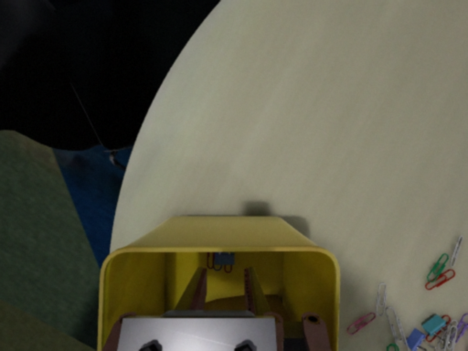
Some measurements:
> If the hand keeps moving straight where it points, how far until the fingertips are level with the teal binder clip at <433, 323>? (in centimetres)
4.9 centimetres more.
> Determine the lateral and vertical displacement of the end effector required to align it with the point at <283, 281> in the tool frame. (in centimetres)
It's 5.6 centimetres right and 2.6 centimetres down in the gripper's frame.
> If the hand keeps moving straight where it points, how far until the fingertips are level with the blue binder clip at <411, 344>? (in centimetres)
5.0 centimetres more.
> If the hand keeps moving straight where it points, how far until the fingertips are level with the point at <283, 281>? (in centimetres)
5.0 centimetres more.
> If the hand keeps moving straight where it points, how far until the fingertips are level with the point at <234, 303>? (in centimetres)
4.0 centimetres more.
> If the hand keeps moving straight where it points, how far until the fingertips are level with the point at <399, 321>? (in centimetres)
5.3 centimetres more.
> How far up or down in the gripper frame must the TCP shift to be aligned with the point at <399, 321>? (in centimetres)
You'd move 6.8 centimetres down.
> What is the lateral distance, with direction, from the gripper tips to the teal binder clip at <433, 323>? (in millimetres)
It's 204 millimetres right.
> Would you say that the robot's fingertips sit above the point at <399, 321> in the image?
Yes.
